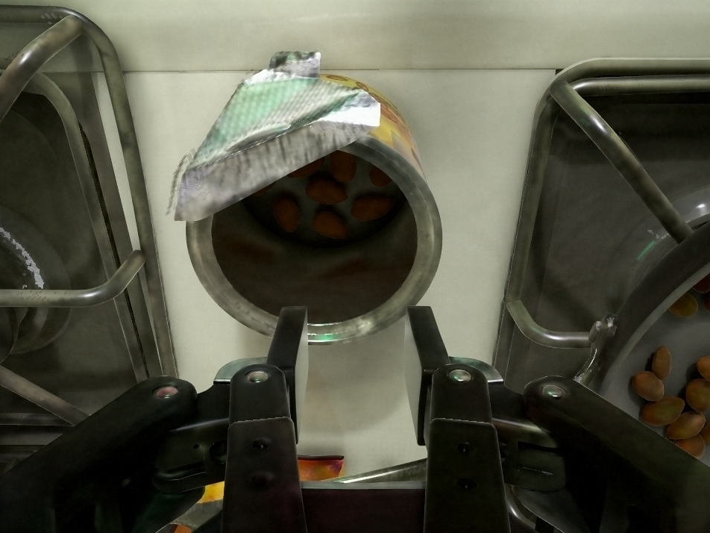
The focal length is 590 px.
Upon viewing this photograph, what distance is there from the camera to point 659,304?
193 millimetres

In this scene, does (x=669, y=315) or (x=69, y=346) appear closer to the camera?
(x=669, y=315)

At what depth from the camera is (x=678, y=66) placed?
0.754 feet

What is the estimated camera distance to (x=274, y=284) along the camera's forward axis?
0.791ft

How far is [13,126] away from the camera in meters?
0.26

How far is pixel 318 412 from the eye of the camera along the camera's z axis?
33.5 centimetres

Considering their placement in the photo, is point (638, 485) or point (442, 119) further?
point (442, 119)

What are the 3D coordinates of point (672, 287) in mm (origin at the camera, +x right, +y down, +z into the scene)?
(101, 7, 192)

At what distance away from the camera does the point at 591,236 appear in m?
0.29

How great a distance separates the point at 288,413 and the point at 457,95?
16.5 cm

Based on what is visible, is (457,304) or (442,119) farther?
(457,304)

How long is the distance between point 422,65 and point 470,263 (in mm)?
96

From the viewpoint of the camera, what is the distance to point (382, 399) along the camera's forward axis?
1.082 ft

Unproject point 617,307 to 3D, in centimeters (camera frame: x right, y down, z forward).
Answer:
(13.8, 2.2, 31.4)

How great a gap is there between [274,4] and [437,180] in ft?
0.32

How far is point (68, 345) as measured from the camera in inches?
13.12
